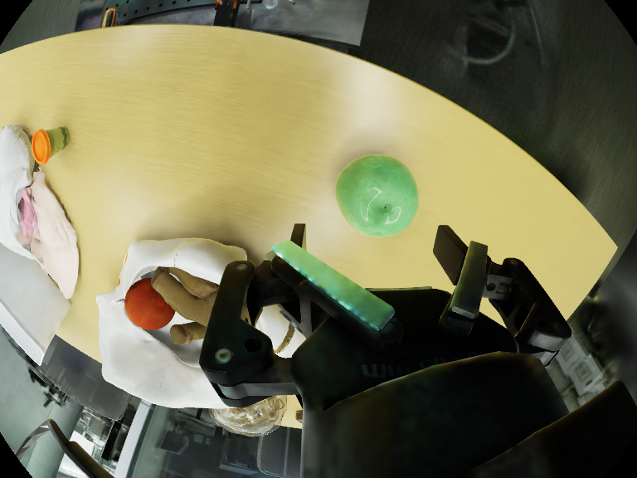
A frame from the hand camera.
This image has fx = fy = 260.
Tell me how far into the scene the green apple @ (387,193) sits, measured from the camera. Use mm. 205 mm from the camera.
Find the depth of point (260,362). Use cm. 7 cm from the camera.
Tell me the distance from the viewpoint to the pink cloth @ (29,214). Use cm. It's roughly 25 cm from the lens.
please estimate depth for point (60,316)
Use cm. It's 37 cm away.
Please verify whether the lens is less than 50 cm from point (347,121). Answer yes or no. yes
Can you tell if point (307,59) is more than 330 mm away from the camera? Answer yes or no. no
